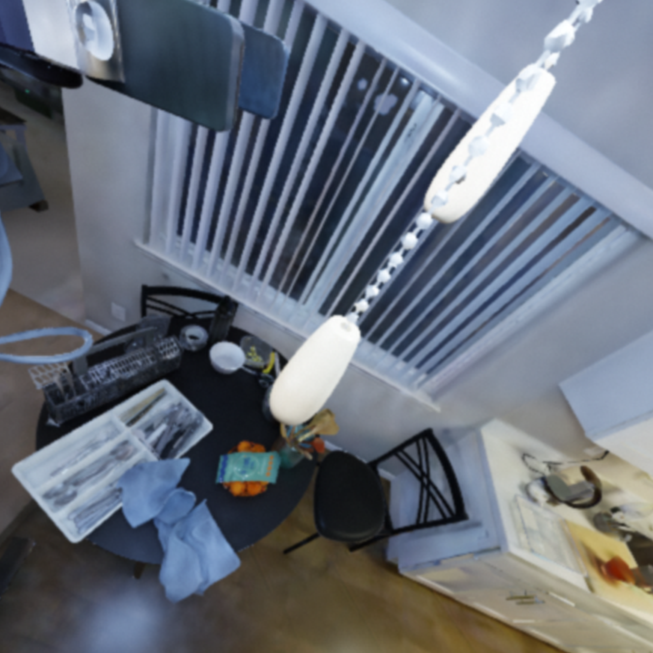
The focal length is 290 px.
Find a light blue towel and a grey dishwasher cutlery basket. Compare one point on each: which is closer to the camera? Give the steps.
Light blue towel: pixel (201, 548), depth ~ 92.3 cm
Grey dishwasher cutlery basket: pixel (113, 382), depth ~ 101.6 cm
Compare the depths: 92.3 < 101.6
Closer to the camera: light blue towel
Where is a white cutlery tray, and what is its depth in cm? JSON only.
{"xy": [39, 477], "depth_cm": 87.2}
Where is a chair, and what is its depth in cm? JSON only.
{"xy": [364, 501], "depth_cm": 156.7}
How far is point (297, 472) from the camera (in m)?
1.23
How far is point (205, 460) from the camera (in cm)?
110.3
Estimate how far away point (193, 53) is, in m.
0.07
